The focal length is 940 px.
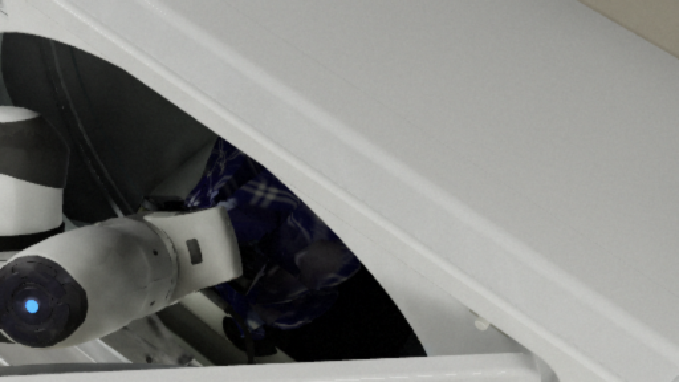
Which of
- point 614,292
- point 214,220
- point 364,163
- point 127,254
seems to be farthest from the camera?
point 214,220

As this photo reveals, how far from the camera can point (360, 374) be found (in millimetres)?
535

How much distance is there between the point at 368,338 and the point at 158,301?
0.34 meters

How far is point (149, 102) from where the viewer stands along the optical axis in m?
1.21

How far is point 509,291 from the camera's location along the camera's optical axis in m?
0.53

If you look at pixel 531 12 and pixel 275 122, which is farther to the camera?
pixel 531 12

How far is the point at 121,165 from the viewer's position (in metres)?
1.18

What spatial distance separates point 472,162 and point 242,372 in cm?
17.5

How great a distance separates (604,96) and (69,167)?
73.2cm

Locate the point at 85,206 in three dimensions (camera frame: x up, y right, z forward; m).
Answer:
(-0.019, -0.310, 1.151)

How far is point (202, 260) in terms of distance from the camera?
0.80 meters

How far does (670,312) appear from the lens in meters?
0.50

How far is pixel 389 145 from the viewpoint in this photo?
1.746 feet

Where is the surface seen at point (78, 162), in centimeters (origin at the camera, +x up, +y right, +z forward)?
(3.4, -31.4, 113.8)

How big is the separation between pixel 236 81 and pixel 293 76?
0.04m

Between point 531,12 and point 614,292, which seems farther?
point 531,12

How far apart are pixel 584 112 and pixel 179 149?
76.3 cm

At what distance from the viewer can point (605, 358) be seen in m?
0.52

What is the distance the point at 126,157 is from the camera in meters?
1.19

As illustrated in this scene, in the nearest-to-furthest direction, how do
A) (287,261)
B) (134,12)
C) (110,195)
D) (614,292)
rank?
(614,292) → (134,12) → (287,261) → (110,195)

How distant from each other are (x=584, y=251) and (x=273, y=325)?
0.56m

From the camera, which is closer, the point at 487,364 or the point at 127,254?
the point at 487,364

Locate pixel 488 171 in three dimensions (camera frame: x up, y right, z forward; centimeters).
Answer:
(1.1, 8.4, 53.3)
